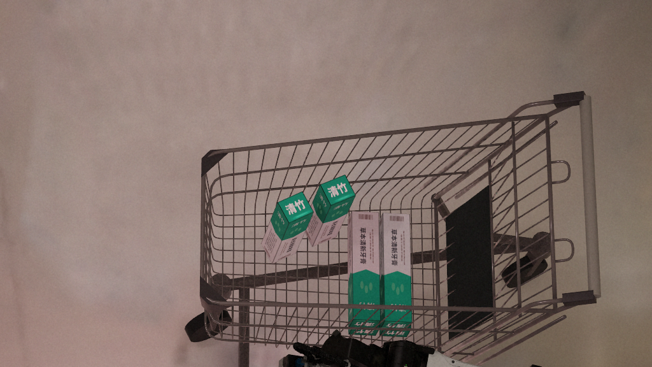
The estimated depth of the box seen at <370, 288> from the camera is 475 cm.
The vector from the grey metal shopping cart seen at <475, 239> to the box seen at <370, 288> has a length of 22 cm.
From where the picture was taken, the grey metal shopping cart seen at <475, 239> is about 475 cm away.
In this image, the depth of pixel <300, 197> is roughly 465 cm.
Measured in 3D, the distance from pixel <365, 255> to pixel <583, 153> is 53 cm.
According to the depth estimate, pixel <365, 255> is 477 cm from the camera.
